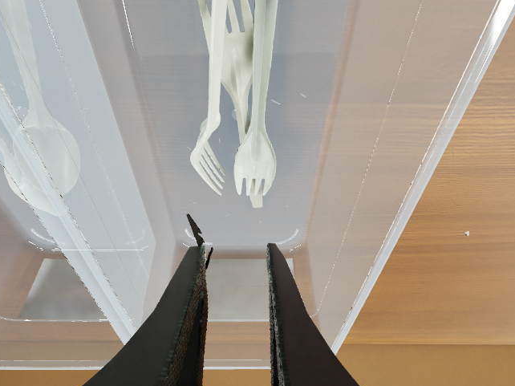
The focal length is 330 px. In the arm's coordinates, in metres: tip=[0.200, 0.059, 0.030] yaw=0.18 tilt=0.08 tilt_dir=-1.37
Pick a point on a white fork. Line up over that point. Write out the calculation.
White fork: pixel (254, 153)
Where the gripper would land: (241, 103)
Gap right in the image: about 0.007 m
Gap up in the image: about -0.033 m
Image right, in the arm's axes = (cos(yaw), sin(yaw)) = (cos(0.18), sin(0.18)) = (0.984, 0.179)
Image up, in the arm's axes = (-sin(yaw), cos(yaw)) = (-0.179, 0.984)
Move = gap right * image right + gap up * image up = 0.007 * (0.984, 0.179) + (-0.033) * (-0.179, 0.984) = (0.013, -0.031) m
Target = tip + move = (0.200, 0.059) + (0.013, -0.031) = (0.213, 0.028) m
Distance to move = sqrt(0.013^2 + (-0.031)^2) = 0.034 m
Lined up before moving (within 0.02 m)? 0.034 >= 0.02, so no
